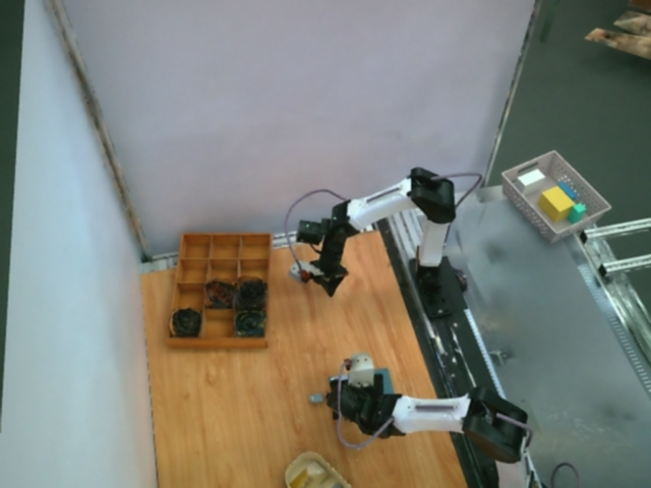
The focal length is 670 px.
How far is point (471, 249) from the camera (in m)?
1.963
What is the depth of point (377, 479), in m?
1.572
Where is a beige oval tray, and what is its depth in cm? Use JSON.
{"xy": [335, 478], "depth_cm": 156.6}
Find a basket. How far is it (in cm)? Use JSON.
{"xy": [533, 218], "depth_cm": 198.4}
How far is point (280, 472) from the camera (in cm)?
157.9
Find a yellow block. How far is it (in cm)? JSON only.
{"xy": [555, 199], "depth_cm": 200.2}
